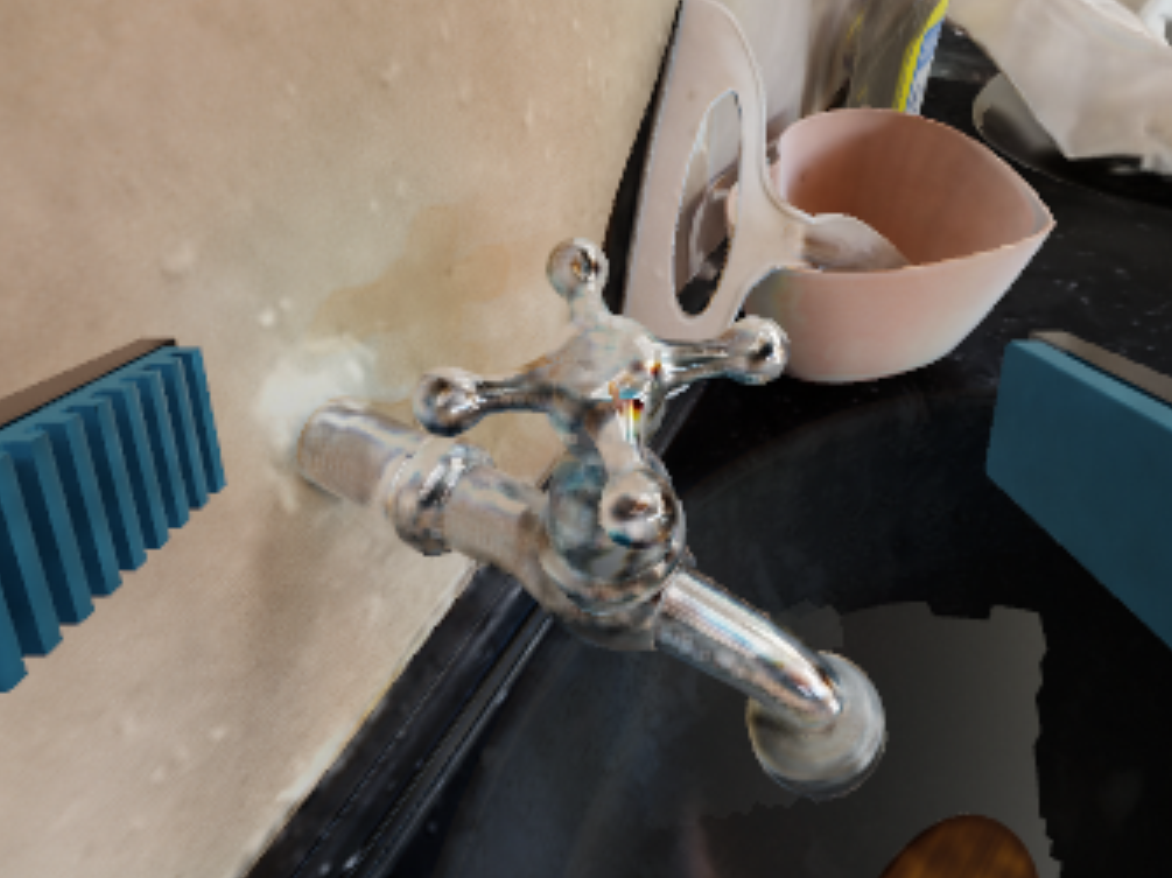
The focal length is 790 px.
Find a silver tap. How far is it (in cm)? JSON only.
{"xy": [666, 610], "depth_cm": 13.9}
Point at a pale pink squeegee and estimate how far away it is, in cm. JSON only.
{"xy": [687, 71], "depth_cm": 25.4}
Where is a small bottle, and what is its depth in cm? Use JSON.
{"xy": [911, 8], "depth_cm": 35.5}
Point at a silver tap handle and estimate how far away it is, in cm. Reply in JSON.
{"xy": [613, 397], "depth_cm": 9.6}
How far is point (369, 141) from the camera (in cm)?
16.2
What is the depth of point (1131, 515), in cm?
6.4
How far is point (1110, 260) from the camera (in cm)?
39.2
